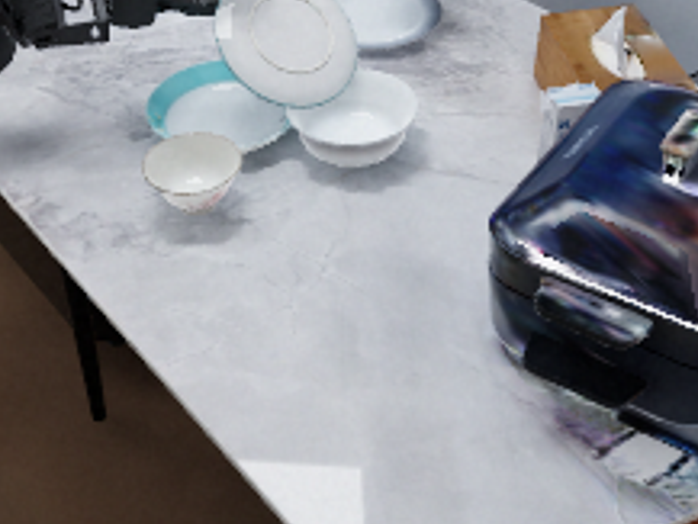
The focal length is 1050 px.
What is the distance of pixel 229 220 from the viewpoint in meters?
1.20

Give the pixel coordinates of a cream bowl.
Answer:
(172, 165)

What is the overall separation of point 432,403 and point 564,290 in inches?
6.96

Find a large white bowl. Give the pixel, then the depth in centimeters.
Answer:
[361,107], 132.9 centimeters

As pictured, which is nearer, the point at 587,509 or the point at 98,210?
the point at 587,509

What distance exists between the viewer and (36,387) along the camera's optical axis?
1992 mm

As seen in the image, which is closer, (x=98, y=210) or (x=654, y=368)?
(x=654, y=368)

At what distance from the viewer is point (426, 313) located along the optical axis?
1087 mm

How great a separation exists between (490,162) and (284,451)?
19.09 inches

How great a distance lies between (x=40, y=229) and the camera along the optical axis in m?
1.19

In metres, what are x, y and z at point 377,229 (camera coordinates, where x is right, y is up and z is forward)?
(0.031, 0.036, 1.183)

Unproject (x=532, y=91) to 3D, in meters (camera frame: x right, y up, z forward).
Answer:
(0.235, 0.220, 1.378)

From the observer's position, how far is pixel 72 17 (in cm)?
154.8

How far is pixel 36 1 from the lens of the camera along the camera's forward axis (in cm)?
118.5

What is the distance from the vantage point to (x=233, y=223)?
1195 millimetres

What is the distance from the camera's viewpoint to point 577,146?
1.01m

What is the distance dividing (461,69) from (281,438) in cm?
65.4

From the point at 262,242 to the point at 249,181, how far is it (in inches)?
4.43
